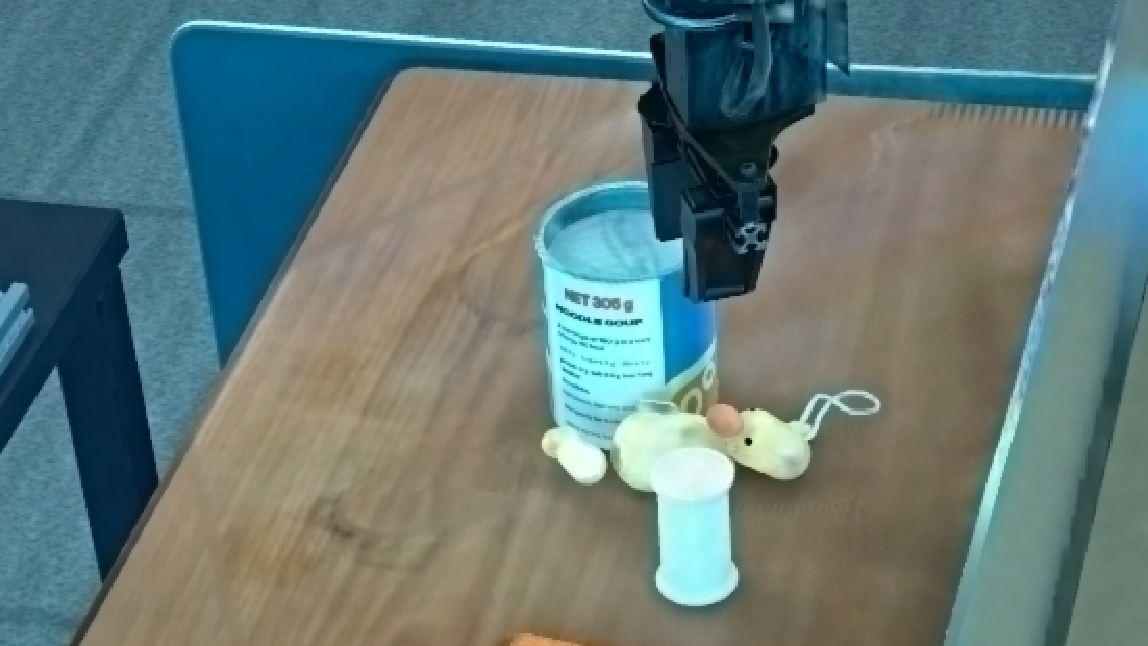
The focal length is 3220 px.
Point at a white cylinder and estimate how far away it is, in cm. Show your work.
Position in the image: (690, 561)
Edges: (690, 448), (697, 606)
Size in the image = sqrt((697 - 690)**2 + (606 - 448)**2) = 158 px
True size ~ 5.6 cm
Depth = focal length * true size / size in the image = 3220 * 5.6 / 158 = 114.1 cm
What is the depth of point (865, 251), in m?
1.296
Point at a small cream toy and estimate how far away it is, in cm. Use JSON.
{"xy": [644, 442], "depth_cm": 117.5}
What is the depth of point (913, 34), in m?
2.740
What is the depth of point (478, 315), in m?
1.289
